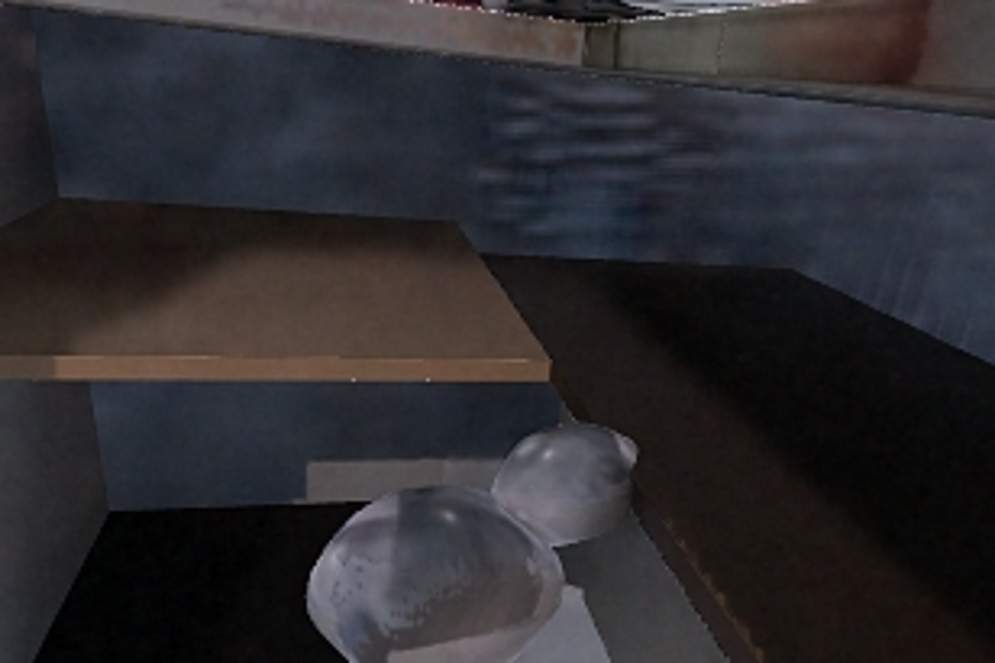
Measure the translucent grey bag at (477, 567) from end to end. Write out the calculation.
Real size ≈ 18.4 cm
Opposite edges: (320, 633), (629, 504)
Size in pixels = sqrt((629 - 320)^2 + (633 - 504)^2) = 335 px
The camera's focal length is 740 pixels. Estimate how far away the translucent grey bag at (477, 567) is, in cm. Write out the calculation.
Distance from the camera = focal length * real size / size in pixels = 740 * 18.4 / 335 = 40.6 cm
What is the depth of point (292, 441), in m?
1.173
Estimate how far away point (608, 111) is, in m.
1.075
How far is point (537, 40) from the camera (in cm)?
47.2
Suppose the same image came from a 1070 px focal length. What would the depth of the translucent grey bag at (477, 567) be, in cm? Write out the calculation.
Distance from the camera = focal length * real size / size in pixels = 1070 * 18.4 / 335 = 58.8 cm
